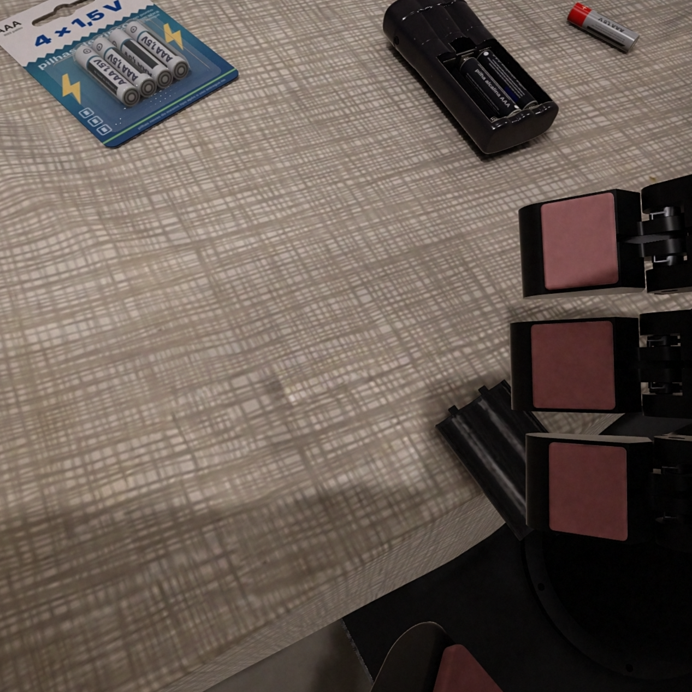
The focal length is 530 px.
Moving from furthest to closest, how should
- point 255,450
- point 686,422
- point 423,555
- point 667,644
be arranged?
1. point 686,422
2. point 667,644
3. point 423,555
4. point 255,450

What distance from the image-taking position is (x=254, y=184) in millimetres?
261

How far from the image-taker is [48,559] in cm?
18.4

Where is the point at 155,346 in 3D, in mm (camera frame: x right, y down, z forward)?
(-80, 0, 223)

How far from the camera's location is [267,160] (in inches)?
10.58

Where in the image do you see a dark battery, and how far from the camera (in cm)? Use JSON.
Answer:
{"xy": [492, 98], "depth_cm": 27.0}

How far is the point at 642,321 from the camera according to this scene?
0.145 m

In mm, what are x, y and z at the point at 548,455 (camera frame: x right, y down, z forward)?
(56, 30, 146)

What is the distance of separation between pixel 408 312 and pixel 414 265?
26 mm

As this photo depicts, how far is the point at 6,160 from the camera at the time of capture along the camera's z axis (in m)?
0.252

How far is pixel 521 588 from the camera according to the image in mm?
499

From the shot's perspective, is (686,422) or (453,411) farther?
(686,422)

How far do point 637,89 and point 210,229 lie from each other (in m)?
0.260

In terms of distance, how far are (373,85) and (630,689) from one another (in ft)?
1.767

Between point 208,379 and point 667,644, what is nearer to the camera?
point 208,379

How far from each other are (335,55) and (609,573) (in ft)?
1.322

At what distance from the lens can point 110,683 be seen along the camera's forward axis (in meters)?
0.170

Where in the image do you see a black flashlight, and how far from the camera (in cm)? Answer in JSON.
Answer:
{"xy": [445, 32], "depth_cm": 28.3}

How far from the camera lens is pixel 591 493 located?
138mm
